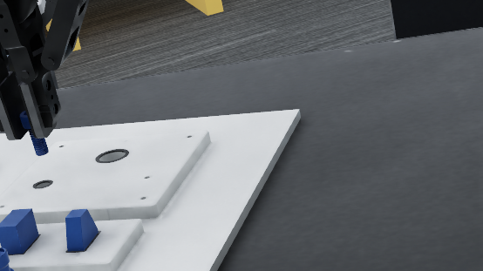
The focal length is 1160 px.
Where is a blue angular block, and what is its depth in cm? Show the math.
Location: (85, 229)
Edge pixels: (80, 209), (83, 250)
Size in the image = √((83 - 80)² + (250 - 209)²) = 41 px
Actual size ≈ 2.2 cm
Depth = focal length · actual size / size in the image = 1160 · 2.2 / 41 = 62.2 cm
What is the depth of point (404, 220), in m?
0.60
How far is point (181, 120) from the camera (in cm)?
79.7
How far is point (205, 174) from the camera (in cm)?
69.6
